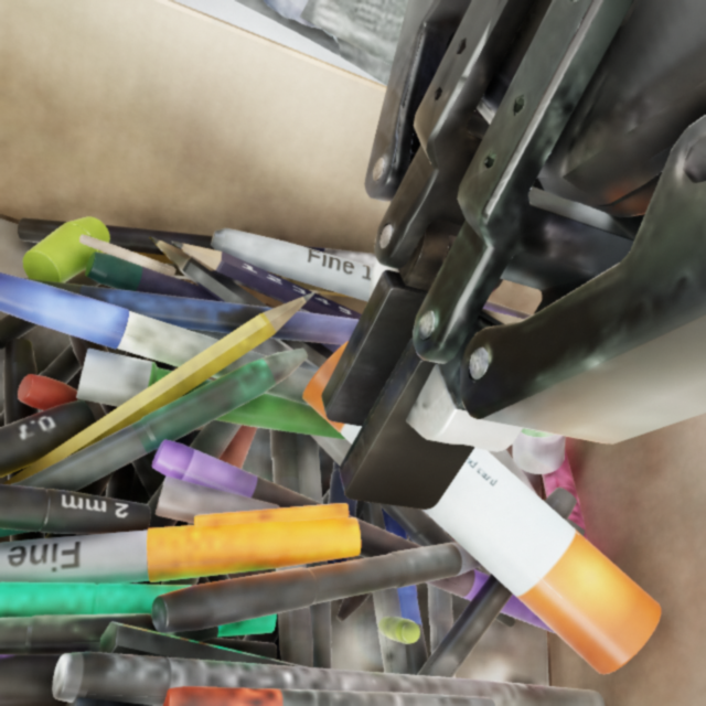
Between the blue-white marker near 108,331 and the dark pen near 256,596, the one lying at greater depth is the blue-white marker.
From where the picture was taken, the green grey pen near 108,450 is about 19cm away.
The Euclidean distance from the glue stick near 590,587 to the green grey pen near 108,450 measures 13cm.
